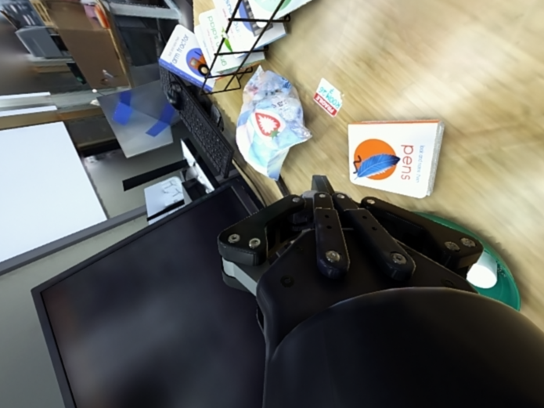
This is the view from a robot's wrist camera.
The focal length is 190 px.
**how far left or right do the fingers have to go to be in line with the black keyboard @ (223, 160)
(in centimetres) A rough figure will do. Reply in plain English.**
The left-right offset of the black keyboard @ (223, 160) with respect to the end effector is 20 centimetres left.

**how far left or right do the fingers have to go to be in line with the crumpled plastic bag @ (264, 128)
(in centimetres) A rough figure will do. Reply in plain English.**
The left-right offset of the crumpled plastic bag @ (264, 128) with respect to the end effector is 6 centimetres left.

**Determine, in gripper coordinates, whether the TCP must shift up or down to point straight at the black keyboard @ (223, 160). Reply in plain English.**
In gripper coordinates, the vertical direction toward the black keyboard @ (223, 160) is down.

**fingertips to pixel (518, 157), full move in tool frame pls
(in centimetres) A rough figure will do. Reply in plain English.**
Using the gripper's own axes, the move from the fingertips to pixel (518, 157) is 19 centimetres right, 2 centimetres up and 1 centimetre forward.

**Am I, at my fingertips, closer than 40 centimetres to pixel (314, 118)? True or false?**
true

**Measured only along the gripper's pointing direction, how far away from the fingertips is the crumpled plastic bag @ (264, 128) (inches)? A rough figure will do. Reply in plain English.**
The fingertips would come level with the crumpled plastic bag @ (264, 128) after a forward move of 6 inches.

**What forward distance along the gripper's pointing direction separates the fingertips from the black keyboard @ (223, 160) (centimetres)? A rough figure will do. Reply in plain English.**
Ignoring sideways offset, the black keyboard @ (223, 160) is ahead of the fingertips along the gripper's axis by 35 centimetres.

